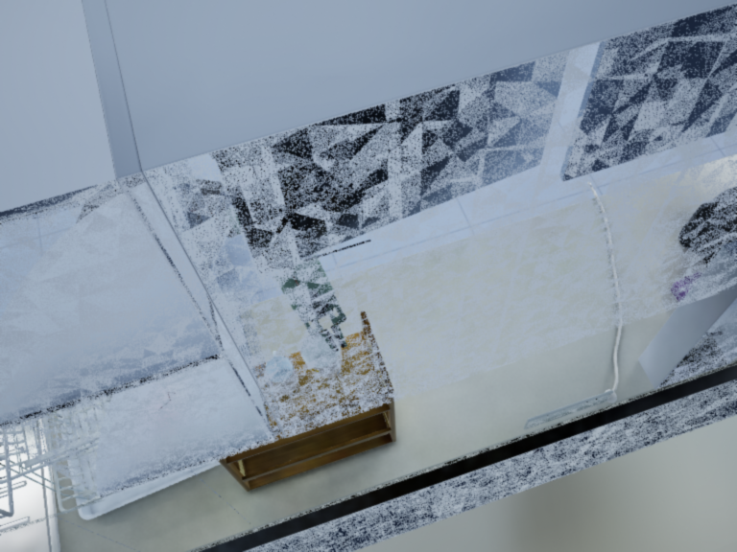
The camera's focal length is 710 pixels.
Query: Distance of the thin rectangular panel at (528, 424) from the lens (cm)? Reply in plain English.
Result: As far as I can tell, the thin rectangular panel at (528, 424) is 172 cm from the camera.
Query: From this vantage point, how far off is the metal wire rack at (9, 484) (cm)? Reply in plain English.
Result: The image puts the metal wire rack at (9, 484) at a depth of 116 cm.
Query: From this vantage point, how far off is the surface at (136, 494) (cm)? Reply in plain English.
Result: Measured from the camera, the surface at (136, 494) is 178 cm away.
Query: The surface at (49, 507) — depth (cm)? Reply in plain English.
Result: The surface at (49, 507) has a depth from the camera of 178 cm.
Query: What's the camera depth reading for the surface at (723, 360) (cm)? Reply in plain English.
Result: The camera sees the surface at (723, 360) at a depth of 188 cm.
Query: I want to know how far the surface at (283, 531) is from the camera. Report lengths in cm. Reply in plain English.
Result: As far as I can tell, the surface at (283, 531) is 194 cm from the camera.
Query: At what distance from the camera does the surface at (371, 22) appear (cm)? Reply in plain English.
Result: In camera coordinates, the surface at (371, 22) has a depth of 63 cm.
